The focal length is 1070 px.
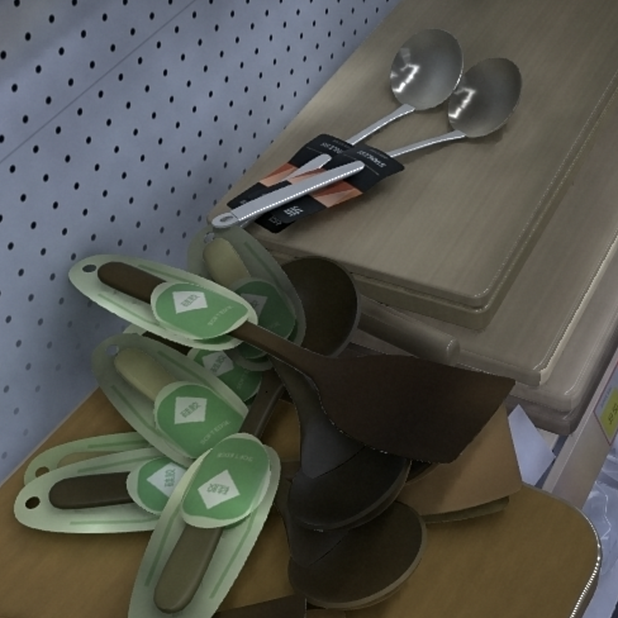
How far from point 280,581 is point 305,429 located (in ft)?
0.328

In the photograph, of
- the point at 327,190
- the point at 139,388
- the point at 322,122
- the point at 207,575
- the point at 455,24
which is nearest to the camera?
the point at 207,575

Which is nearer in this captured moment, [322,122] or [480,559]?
[480,559]

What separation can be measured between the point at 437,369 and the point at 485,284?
12.5 centimetres

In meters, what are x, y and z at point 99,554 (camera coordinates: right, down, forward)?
(-0.143, 0.168, 0.734)

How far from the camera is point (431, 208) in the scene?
0.887 meters

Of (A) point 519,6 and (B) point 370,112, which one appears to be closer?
(B) point 370,112

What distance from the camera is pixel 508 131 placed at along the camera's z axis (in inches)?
37.51

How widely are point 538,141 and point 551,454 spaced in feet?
0.923

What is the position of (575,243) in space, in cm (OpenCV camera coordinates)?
(22.2, -5.4, 89.4)

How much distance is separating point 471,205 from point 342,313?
163 mm

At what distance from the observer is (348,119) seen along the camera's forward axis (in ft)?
3.256

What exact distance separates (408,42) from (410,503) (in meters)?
0.477

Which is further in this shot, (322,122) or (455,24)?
(455,24)

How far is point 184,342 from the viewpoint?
0.744 metres

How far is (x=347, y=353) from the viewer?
0.906 meters

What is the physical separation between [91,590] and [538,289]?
413 millimetres

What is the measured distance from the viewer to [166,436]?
0.758 meters

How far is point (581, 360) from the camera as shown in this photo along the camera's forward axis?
831 millimetres

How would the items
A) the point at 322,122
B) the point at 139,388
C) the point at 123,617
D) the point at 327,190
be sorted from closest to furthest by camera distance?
the point at 123,617, the point at 139,388, the point at 327,190, the point at 322,122

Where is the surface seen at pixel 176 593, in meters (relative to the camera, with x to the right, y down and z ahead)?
(-0.078, 0.166, 0.629)

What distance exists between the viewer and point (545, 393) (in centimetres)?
81.7

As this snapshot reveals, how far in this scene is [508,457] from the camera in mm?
712
